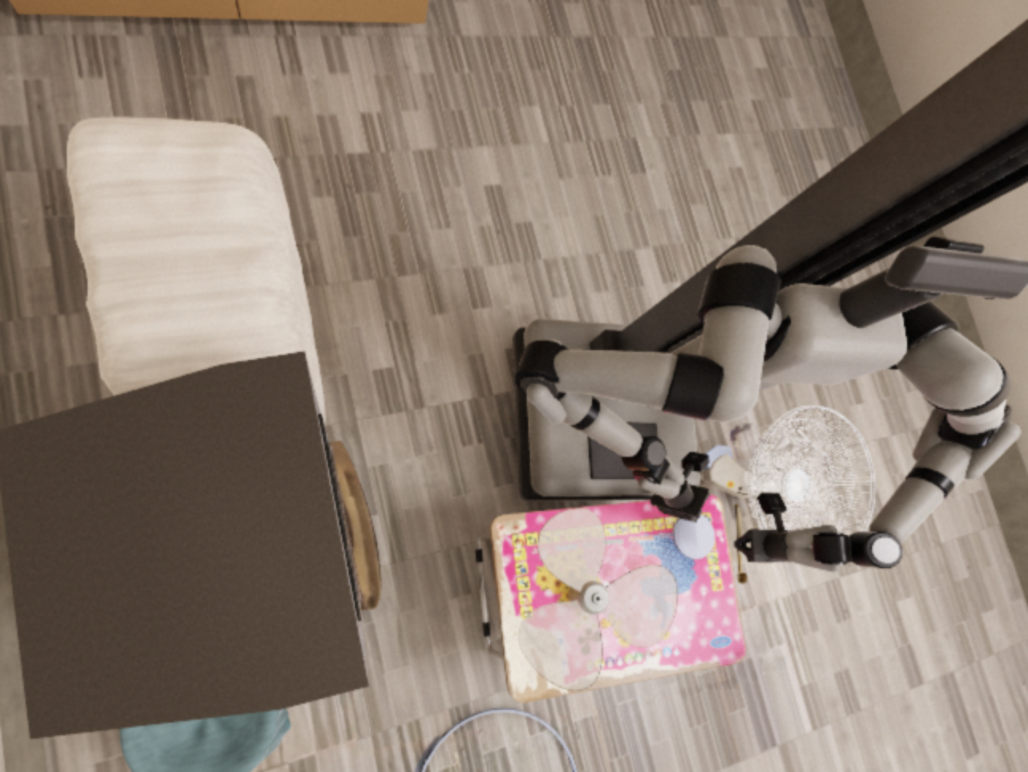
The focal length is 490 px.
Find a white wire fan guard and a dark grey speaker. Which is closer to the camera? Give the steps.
White wire fan guard: pixel (788, 494), depth ≈ 140.1 cm
Dark grey speaker: pixel (185, 557), depth ≈ 56.3 cm
Comparison: 56.3 < 140.1
Closer to the camera: dark grey speaker
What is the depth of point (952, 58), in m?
1.68
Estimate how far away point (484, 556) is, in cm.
137.2
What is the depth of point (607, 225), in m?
1.63
